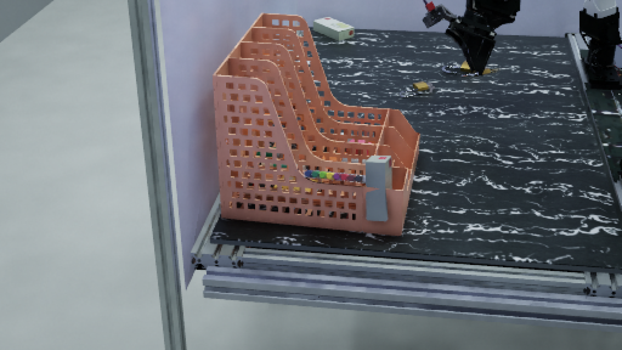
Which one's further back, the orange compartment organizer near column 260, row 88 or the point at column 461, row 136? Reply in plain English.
The more distant is the point at column 461, row 136.
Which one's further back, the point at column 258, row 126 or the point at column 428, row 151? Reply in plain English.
The more distant is the point at column 428, row 151.
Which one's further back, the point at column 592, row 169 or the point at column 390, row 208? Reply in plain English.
The more distant is the point at column 592, row 169.
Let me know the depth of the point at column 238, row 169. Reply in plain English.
Roughly 5.0 ft from the viewpoint.
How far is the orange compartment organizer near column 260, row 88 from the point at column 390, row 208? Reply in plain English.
My estimate is 1.0 ft.
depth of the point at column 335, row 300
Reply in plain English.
That's 4.9 ft.
